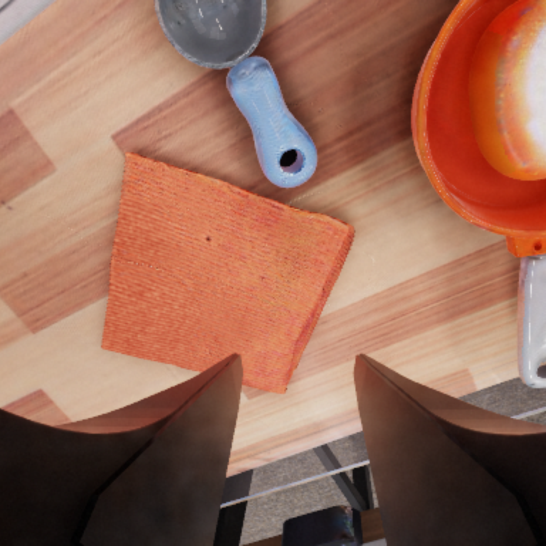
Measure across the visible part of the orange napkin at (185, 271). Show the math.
Physical span ≈ 10.4 cm
Edge pixels: (112, 249), (321, 313)
Span in the image = √((321 - 112)² + (313 - 249)²) = 219 px
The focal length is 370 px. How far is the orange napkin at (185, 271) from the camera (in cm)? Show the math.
Distance from the camera = focal length × physical span / span in the image = 370 × 10.4 / 219 = 17.6 cm
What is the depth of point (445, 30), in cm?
11.3
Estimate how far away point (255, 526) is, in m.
1.089
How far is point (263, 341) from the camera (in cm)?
18.8
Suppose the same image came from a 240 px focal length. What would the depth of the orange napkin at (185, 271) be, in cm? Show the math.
Distance from the camera = focal length × physical span / span in the image = 240 × 10.4 / 219 = 11.4 cm
